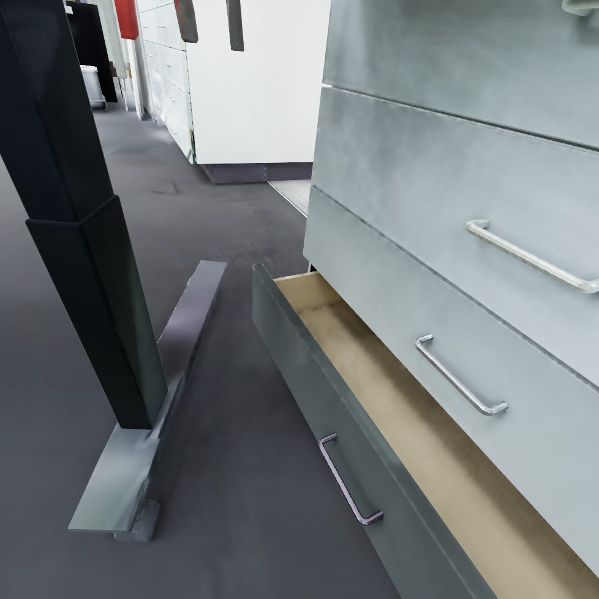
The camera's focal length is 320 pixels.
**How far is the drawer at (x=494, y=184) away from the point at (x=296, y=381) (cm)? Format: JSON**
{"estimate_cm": 37.4}

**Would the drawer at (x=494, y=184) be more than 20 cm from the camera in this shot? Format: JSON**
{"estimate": true}

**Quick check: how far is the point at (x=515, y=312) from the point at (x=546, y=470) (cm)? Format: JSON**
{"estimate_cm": 14.5}

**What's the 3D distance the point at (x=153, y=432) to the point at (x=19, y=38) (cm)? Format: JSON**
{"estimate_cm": 48.1}

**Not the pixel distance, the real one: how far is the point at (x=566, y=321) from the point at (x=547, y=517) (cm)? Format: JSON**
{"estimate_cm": 19.0}

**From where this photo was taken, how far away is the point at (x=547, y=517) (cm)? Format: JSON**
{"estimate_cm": 28.8}

